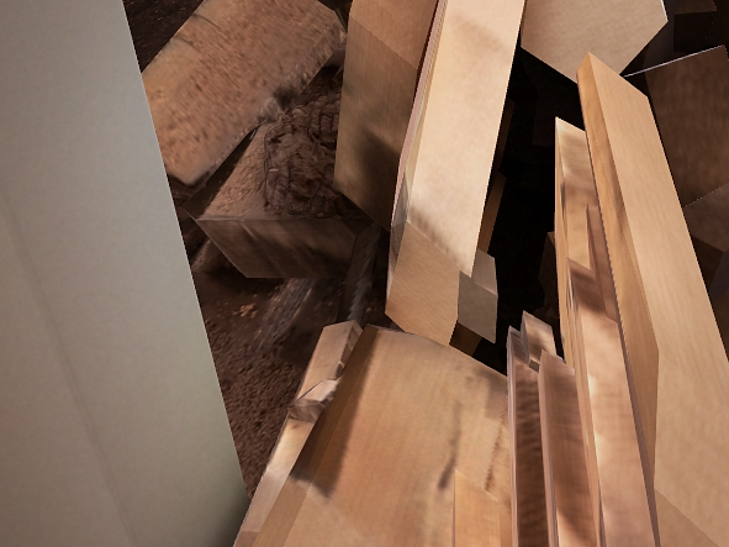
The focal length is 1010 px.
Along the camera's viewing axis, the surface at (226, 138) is 4.3ft out.
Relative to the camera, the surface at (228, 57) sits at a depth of 4.4ft.
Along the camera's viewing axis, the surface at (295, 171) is 3.9ft out.
